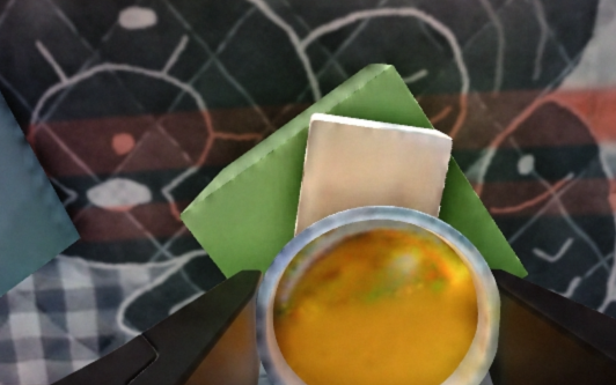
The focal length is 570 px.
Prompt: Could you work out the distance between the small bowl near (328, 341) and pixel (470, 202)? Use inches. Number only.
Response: 2.0

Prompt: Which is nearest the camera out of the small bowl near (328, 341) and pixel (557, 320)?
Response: pixel (557, 320)

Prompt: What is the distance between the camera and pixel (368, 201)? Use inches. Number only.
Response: 4.7

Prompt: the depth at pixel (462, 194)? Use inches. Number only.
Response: 5.2

